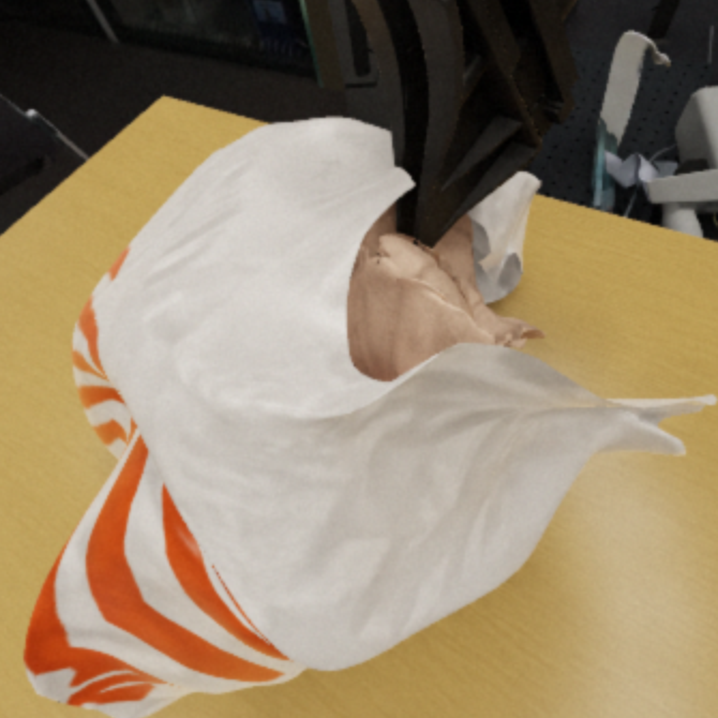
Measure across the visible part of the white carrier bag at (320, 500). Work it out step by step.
Real span ≈ 21.5 cm
Edge pixels: (83, 307), (456, 610)
Span in the image = sqrt((456 - 83)^2 + (610 - 307)^2) = 481 px
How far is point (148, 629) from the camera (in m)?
0.175
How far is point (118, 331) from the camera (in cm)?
16.6
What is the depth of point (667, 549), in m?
0.295
